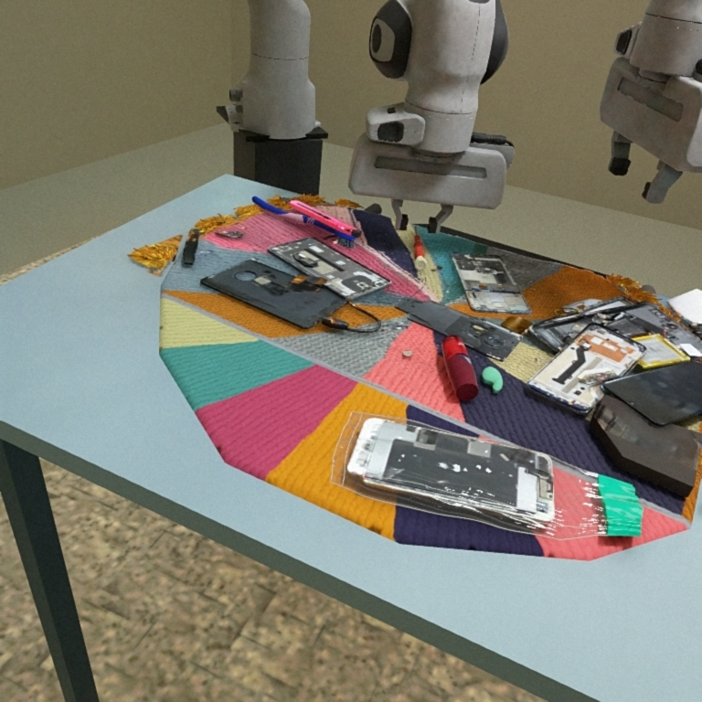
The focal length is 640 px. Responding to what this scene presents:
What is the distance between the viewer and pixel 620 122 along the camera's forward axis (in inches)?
28.03

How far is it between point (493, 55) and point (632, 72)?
19.3cm

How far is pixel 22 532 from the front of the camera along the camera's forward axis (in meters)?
0.754

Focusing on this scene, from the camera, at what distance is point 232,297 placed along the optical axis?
74.1cm

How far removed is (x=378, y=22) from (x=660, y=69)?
332 mm

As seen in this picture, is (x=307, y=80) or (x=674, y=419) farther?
(x=307, y=80)

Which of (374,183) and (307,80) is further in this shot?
(307,80)

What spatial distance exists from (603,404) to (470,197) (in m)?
0.334

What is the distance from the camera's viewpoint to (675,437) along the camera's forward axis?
592 millimetres

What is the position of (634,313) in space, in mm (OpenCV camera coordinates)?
(350, -47, 790)

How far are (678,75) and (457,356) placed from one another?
34.0 centimetres

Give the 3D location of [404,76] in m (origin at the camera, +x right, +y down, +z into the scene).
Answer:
(0.064, -0.329, 0.767)

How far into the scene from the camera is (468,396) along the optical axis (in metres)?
0.623

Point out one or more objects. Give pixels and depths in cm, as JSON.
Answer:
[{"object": "clear plastic bag", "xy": [462, 464], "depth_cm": 53.0}, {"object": "dark brown block", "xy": [642, 445], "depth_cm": 57.8}, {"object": "phone chassis", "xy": [478, 301], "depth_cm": 78.9}, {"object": "black back cover", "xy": [275, 296], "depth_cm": 75.0}]

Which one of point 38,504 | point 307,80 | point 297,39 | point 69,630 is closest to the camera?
point 38,504

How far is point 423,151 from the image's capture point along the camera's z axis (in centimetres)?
77.9

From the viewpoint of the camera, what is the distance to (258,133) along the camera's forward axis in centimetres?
122.7

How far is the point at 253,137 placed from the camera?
1.215m
